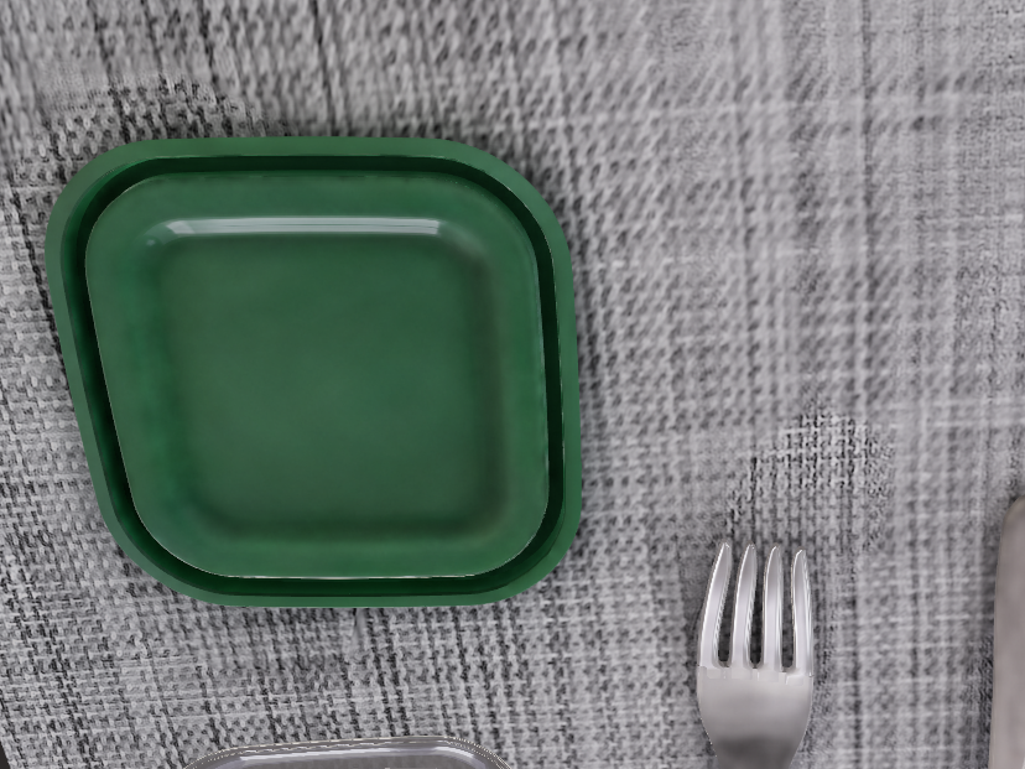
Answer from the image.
<question>need width of the green square lid at 368,364
Report lengths in millimeters.</question>
<answer>About 91 mm</answer>
<question>Give the depth of the green square lid at 368,364 relative to the camera. Report lengths in millimeters.</question>
<answer>About 200 mm</answer>
